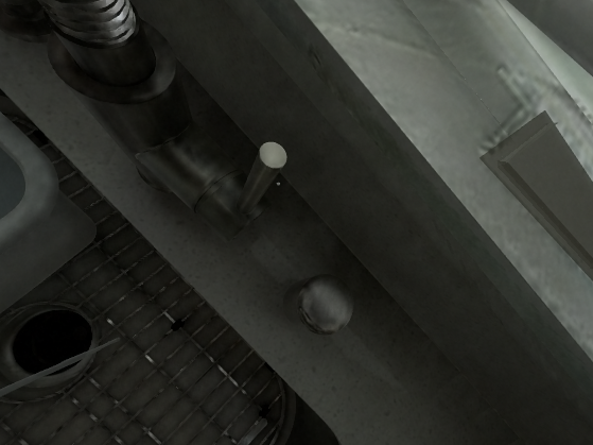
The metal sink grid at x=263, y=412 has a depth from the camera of 39.7 cm.
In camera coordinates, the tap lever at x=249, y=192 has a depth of 13.1 cm.
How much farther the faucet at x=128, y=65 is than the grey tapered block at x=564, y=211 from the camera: 2.5 cm.
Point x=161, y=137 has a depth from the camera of 16.3 cm.
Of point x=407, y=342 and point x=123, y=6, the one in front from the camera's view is point x=123, y=6.
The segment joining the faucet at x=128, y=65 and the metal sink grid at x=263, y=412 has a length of 44.9 cm.
